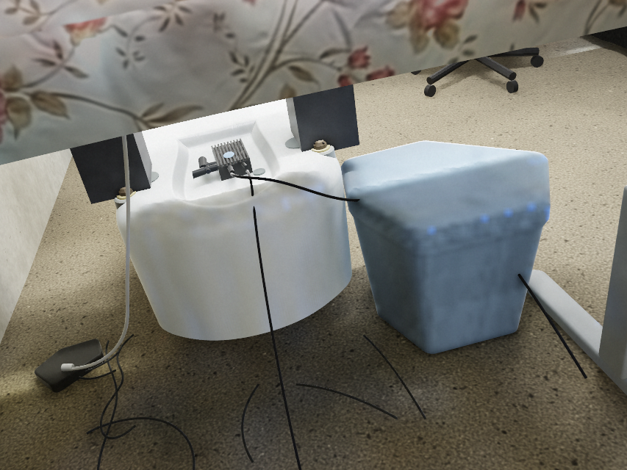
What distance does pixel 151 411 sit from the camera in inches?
52.73

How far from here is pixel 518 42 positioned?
50.4 cm

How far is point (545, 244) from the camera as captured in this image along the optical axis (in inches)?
65.96

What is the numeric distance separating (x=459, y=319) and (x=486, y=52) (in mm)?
904

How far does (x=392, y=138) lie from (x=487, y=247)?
4.310 ft

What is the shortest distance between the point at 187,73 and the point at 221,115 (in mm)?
1238

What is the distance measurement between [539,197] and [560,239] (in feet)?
1.809

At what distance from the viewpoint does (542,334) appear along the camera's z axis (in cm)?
137.9

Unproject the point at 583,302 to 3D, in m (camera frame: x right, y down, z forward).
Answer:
(0.660, 0.164, 1.452)

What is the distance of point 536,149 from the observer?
7.142ft

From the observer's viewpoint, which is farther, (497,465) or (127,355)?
(127,355)

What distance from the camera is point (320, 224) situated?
133.8cm

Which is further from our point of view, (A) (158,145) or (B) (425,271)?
(A) (158,145)

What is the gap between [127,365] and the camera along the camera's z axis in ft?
4.870

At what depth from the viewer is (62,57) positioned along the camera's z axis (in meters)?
0.430

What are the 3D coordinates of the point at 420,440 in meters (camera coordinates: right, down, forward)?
(0.214, 0.410, 1.177)
